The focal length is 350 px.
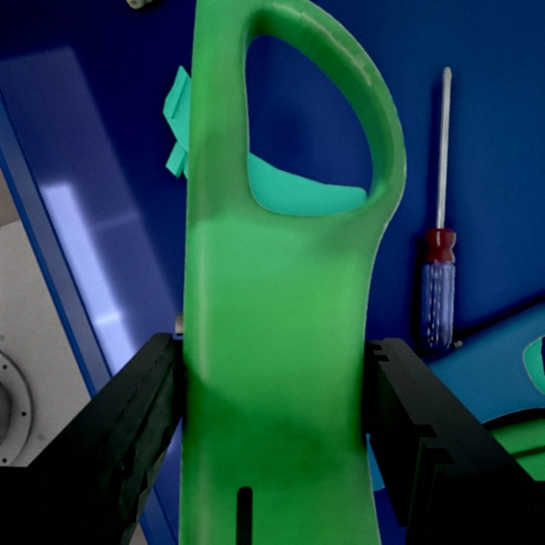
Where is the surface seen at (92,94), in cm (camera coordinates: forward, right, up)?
(16.9, -8.7, 8.6)

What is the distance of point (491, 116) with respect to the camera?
0.166m

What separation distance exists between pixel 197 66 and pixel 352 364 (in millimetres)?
63

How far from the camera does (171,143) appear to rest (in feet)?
0.552

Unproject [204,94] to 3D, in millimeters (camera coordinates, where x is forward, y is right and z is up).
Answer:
(67, -13, 34)

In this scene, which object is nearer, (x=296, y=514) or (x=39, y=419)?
(x=296, y=514)

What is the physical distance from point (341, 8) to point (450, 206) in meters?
0.108

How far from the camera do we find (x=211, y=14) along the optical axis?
69 millimetres

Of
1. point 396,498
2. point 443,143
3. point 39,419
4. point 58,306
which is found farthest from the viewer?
point 39,419

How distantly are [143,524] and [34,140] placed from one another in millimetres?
200

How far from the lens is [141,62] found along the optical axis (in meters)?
0.169

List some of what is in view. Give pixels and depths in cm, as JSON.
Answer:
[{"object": "green lighter", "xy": [239, 355], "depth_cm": 6.0}]

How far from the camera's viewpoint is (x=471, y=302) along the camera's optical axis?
0.544ft

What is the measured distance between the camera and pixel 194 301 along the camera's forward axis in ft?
0.203

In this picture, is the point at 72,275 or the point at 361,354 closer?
the point at 361,354

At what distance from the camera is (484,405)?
14.9 centimetres

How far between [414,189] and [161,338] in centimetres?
14.3

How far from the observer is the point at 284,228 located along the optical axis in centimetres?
6.4
